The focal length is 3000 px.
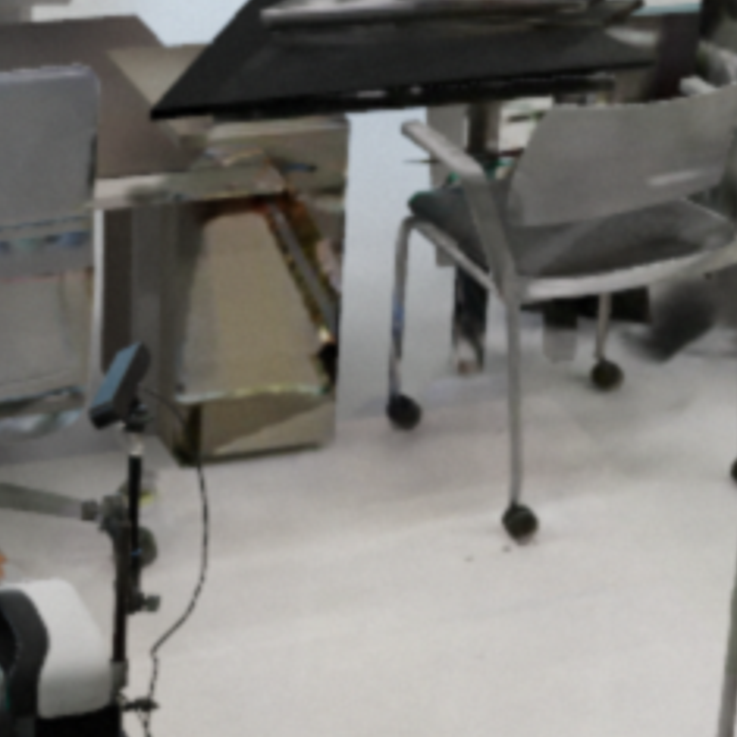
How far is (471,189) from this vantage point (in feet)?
16.537

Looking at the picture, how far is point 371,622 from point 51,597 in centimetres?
175.3

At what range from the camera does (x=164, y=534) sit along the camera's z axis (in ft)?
17.046

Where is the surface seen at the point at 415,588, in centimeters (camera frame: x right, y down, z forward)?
(7.9, 37.1, 507.0)

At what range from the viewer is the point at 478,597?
5051 mm

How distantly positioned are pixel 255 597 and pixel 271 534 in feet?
0.720

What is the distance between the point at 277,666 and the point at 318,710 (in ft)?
0.472

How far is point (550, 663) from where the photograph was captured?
4.869 metres

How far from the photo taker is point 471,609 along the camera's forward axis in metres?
5.012

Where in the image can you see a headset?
(39,663)

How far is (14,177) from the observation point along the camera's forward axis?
448.2 cm

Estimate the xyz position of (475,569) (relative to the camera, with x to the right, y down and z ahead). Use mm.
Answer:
(182, 344, 5138)

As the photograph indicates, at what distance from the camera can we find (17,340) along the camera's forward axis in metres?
4.630

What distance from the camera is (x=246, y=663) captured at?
482.6cm

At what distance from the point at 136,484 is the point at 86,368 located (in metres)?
1.333
